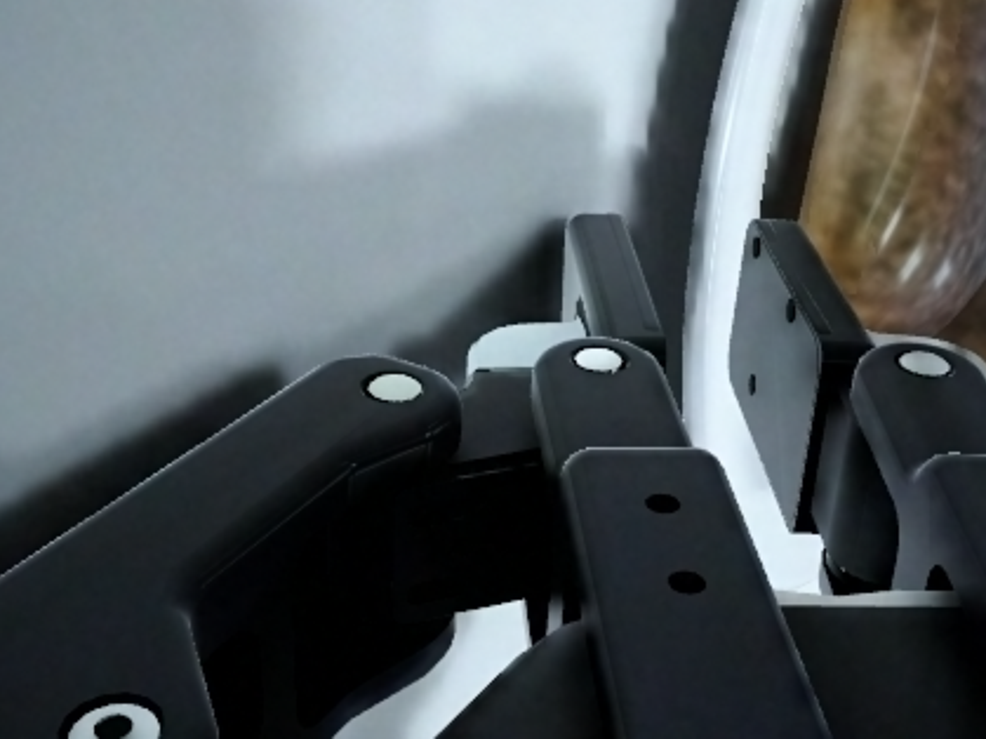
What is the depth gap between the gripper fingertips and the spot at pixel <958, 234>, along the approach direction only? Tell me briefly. 3.9 cm along the approach axis.
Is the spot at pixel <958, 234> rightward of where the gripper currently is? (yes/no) yes
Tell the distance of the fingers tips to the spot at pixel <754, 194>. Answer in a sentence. The fingertips are 3.1 cm from the spot at pixel <754, 194>.
